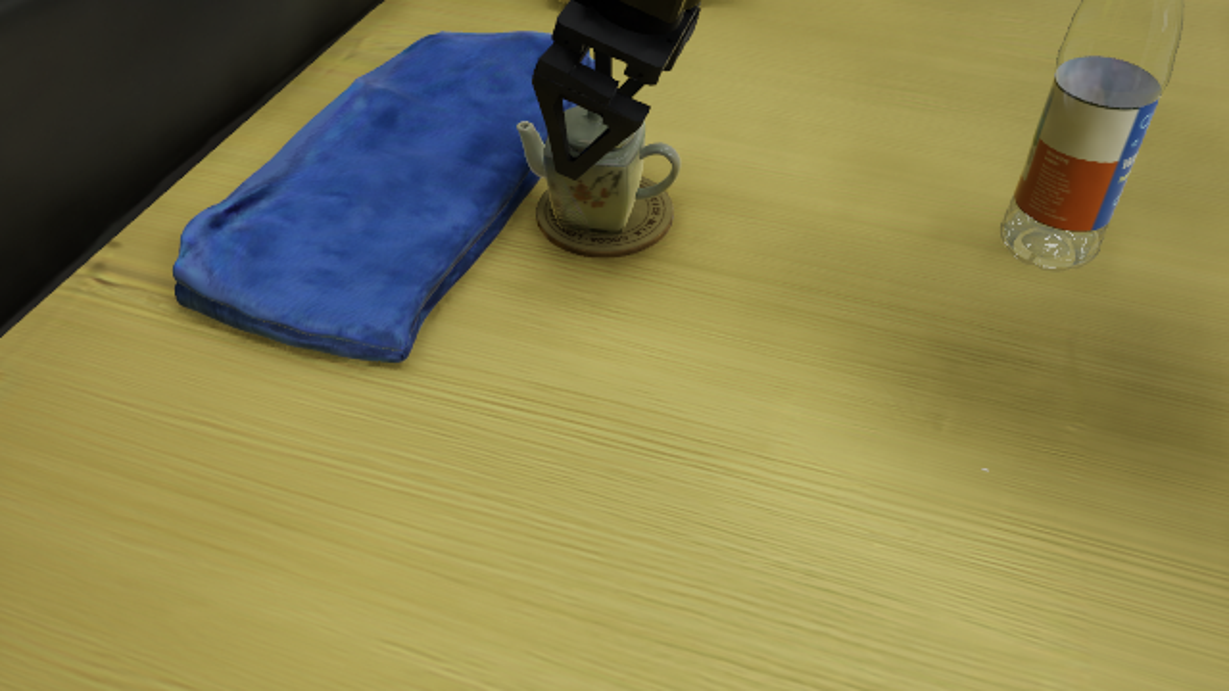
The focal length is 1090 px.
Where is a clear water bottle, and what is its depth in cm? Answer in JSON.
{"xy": [1105, 50], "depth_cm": 60.9}
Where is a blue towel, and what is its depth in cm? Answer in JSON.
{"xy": [406, 125], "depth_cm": 78.9}
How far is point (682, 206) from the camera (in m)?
0.768
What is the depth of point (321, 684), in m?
0.503
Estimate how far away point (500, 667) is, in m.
0.509
